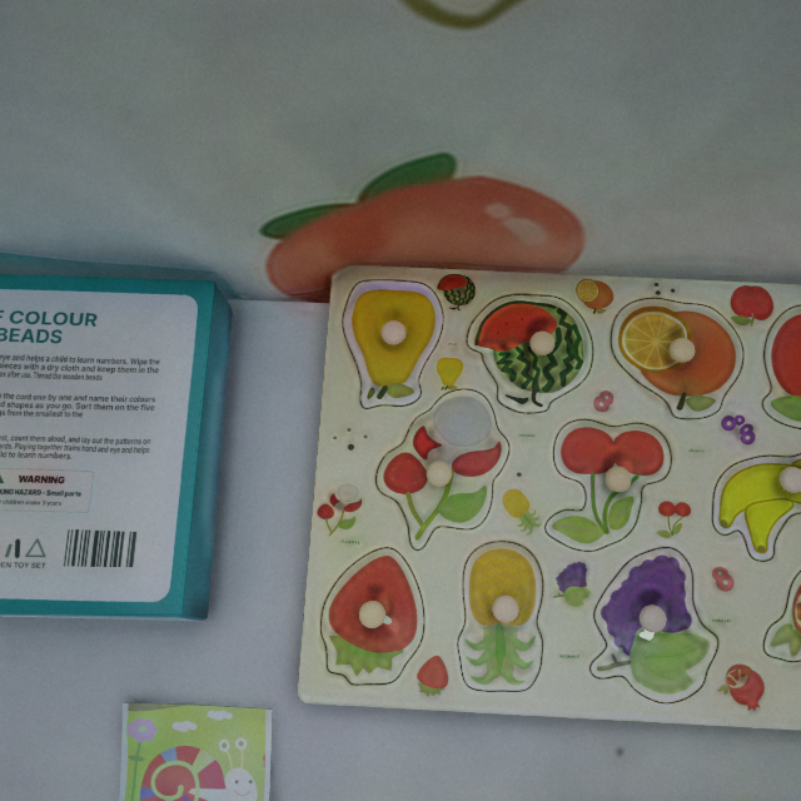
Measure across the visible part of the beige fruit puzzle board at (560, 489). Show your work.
Physical size ≈ 21.0 cm
Endpoints: (548, 717), (572, 274)
Size in the image = √((572 - 548)² + (717 - 274)²) = 444 px
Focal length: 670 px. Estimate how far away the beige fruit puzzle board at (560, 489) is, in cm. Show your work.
Depth = focal length · physical size / size in the image = 670 · 21.0 / 444 = 31.7 cm
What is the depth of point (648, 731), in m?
0.306
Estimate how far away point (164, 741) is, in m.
0.305
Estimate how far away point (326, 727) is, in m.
0.307
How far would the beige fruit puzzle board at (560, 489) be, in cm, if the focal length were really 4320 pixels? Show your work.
Depth = focal length · physical size / size in the image = 4320 · 21.0 / 444 = 204.3 cm
